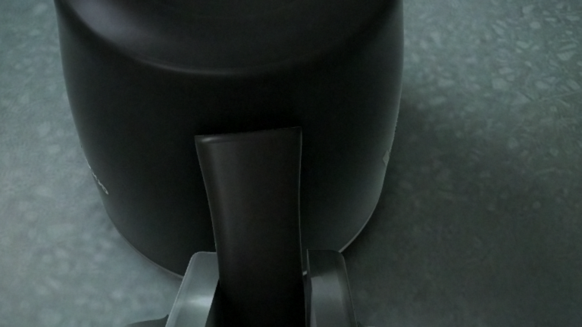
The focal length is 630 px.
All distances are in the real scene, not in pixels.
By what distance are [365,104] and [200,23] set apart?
0.039 m

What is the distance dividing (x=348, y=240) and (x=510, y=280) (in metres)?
0.048

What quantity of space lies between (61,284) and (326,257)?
8.5 centimetres

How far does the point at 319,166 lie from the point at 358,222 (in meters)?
0.046

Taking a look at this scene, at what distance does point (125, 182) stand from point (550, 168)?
0.435ft

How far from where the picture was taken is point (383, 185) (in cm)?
19.6

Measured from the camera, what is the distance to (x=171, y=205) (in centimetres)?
14.1

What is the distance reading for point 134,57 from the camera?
11.1cm

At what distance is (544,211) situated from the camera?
19.3 cm

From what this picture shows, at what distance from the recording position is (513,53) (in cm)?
22.4

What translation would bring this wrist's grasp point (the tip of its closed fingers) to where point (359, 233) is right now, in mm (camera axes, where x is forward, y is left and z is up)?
(45, -25, 9)

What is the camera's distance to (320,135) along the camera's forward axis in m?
0.128

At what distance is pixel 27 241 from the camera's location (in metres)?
0.184

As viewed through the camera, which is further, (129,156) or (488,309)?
(488,309)

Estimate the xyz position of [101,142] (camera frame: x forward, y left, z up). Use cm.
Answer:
(13.7, 4.1, 0.4)

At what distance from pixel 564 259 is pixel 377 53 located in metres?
0.100

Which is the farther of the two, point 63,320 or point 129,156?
point 63,320

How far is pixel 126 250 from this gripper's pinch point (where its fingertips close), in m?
0.059

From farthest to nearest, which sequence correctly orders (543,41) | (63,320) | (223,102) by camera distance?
(543,41)
(63,320)
(223,102)

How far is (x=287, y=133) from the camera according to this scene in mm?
118

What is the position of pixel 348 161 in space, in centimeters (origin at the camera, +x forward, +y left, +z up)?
(14.1, -1.3, 0.0)

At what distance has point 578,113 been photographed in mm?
211

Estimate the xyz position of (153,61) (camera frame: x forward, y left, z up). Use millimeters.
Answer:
(110, 24, 18)

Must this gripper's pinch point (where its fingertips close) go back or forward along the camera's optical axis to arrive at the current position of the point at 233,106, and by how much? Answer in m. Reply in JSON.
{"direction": "back", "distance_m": 0.028}

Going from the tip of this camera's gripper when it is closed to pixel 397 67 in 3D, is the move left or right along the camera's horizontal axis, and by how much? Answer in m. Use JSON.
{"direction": "right", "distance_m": 0.029}

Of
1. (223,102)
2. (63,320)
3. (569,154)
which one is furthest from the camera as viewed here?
(569,154)

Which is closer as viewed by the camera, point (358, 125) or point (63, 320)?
point (358, 125)
